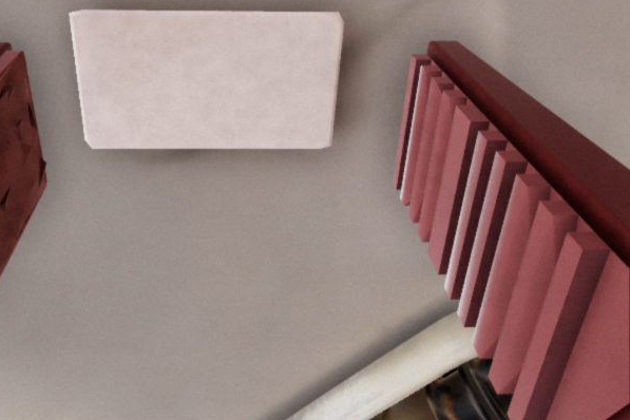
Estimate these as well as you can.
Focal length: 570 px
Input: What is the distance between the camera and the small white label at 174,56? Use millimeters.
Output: 89 mm
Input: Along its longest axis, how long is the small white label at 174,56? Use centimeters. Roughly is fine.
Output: 4 cm
